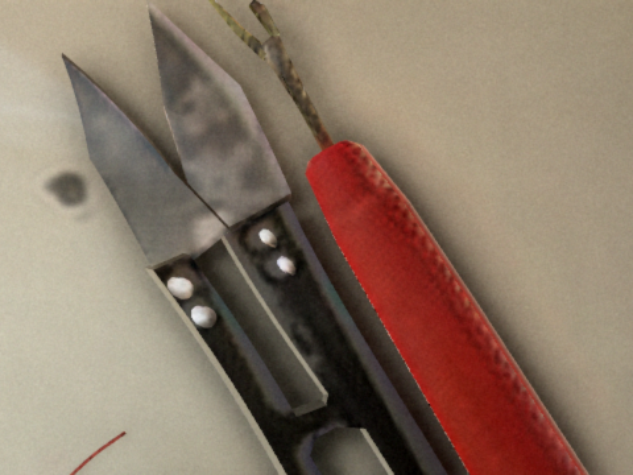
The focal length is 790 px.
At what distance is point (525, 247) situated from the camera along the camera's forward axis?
4.62 inches

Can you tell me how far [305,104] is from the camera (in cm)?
11.3

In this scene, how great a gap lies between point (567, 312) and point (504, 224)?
0.63 inches

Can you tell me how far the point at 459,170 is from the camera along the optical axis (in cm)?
11.8

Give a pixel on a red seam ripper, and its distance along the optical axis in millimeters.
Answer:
(484, 375), 107 millimeters

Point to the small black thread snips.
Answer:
[297,296]

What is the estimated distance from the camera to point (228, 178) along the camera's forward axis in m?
0.12

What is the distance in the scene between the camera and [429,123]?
0.389 feet

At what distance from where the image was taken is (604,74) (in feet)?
0.39

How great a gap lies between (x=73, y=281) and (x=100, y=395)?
1.8cm

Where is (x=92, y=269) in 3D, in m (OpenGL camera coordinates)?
(-0.034, -0.005, -0.119)

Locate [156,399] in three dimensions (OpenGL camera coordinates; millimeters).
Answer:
(-24, -24, -118)

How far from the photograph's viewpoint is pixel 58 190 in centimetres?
12.0

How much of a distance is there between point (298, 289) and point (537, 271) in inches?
1.41

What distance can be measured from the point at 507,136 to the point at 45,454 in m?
0.08

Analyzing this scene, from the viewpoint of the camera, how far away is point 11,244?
4.71 inches
